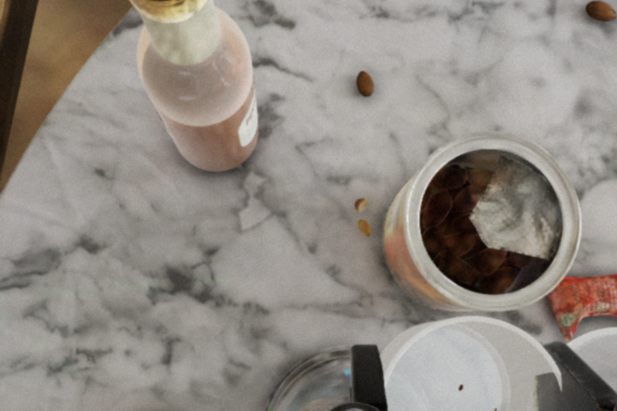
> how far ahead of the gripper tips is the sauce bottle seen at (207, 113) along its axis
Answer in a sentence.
That'd be 10.3 centimeters.
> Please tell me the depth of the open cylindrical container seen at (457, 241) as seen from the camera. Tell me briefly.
Roughly 33.2 centimeters.
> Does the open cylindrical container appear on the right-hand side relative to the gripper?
yep
